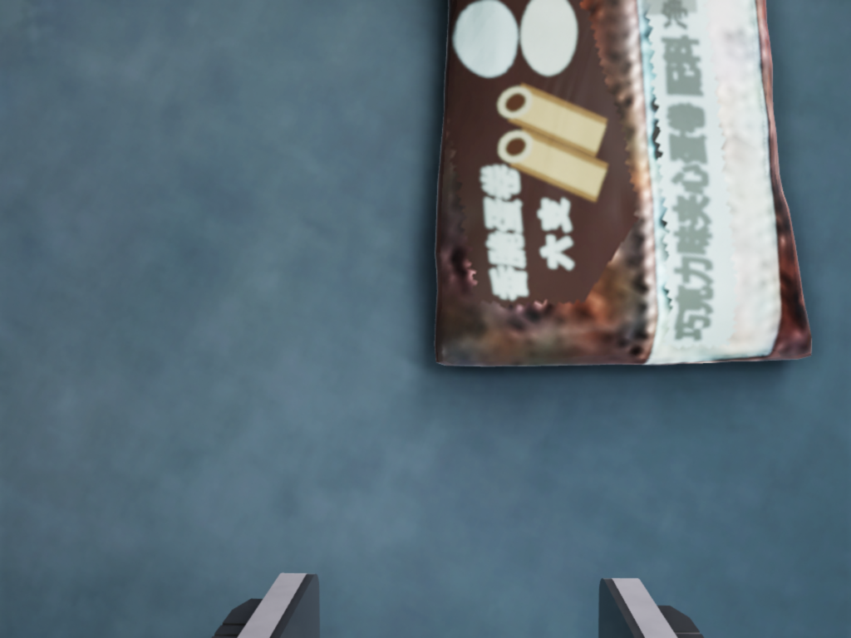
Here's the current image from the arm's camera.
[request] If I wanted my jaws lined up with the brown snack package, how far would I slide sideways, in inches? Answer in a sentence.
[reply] That's 1.6 in to the right.
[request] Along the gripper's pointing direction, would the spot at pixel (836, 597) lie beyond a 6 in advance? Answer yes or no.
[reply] no
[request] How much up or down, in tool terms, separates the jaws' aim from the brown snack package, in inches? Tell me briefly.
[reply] Looks like 3.7 in up.
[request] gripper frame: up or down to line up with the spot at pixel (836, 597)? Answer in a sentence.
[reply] It's down in the gripper's frame.
